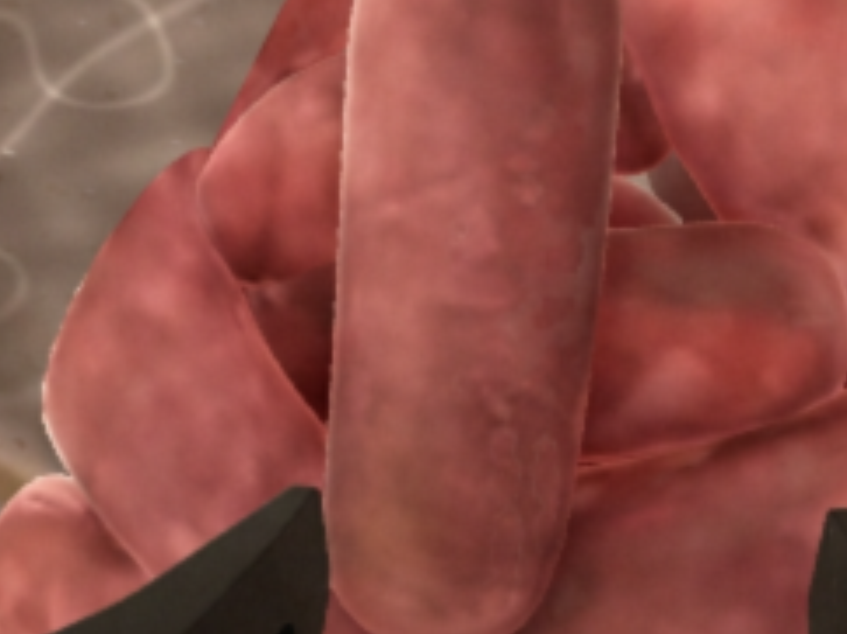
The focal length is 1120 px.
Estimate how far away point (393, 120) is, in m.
0.148
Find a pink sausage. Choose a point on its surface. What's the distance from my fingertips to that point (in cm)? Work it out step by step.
Where the fingertips would meet: pixel (571, 546), depth ≈ 11.4 cm
Pink sausage: pixel (439, 257), depth ≈ 14.7 cm
Ahead = object depth - fingertip depth = 14.7 - 11.4 = 3.3 cm
Right of the fingertips ≈ -1.7 cm
Down from the fingertips ≈ -3.0 cm
Straight-line distance = √(ahead² + right² + down²) = √(3.3² + (-1.7)² + (-3.0)²) = 4.8 cm
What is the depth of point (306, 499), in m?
0.107
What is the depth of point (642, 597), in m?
0.150
